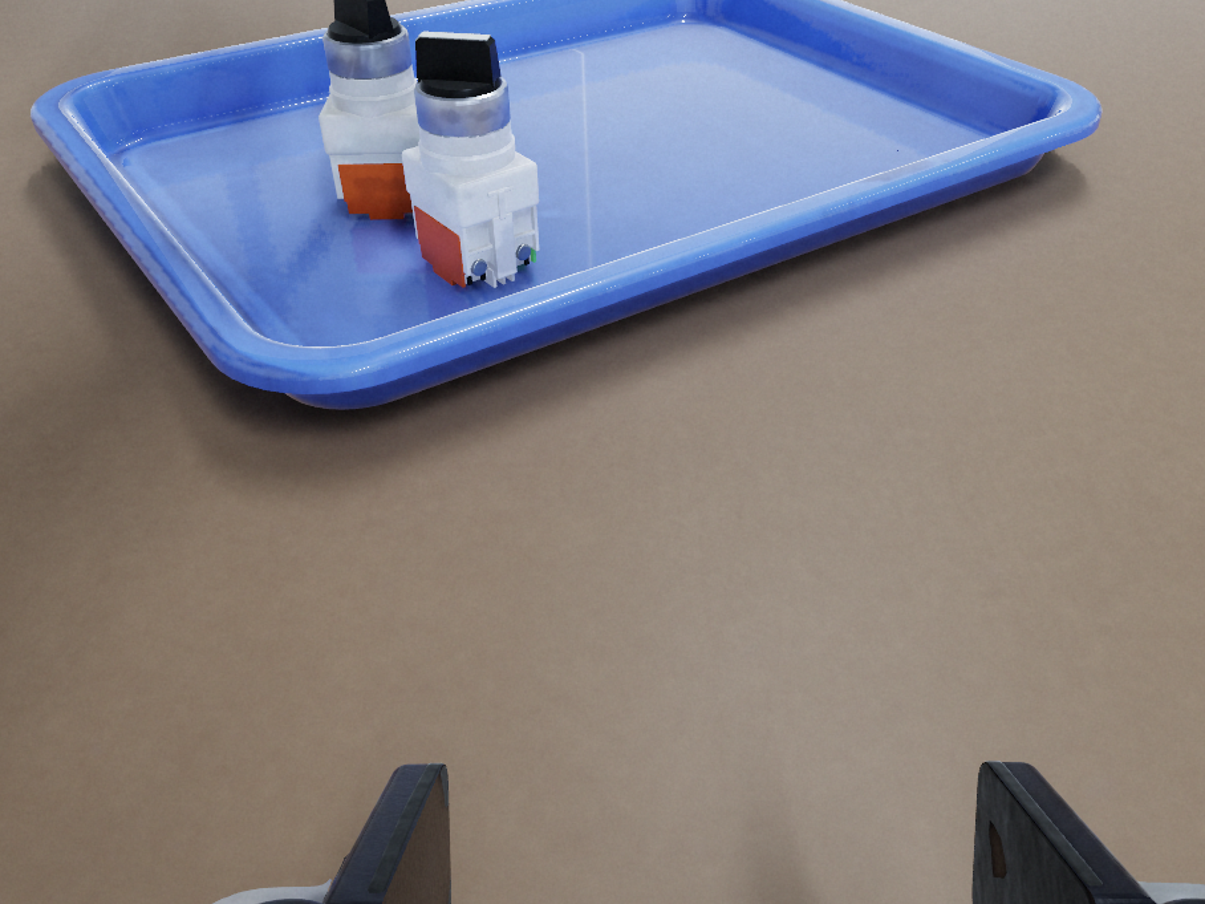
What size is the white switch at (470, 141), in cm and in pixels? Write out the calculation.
Actual size ≈ 7.3 cm
Edge pixels: (470, 33), (470, 285)
Apparent size = 285 - 33 = 252 px
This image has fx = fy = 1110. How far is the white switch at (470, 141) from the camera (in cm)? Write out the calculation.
Distance = focal length * actual size / apparent size = 1110 * 7.3 / 252 = 32.2 cm
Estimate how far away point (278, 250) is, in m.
0.38
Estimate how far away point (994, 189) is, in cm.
41.7
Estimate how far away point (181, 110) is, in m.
0.45
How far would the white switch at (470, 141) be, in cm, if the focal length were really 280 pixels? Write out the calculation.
Distance = focal length * actual size / apparent size = 280 * 7.3 / 252 = 8.1 cm
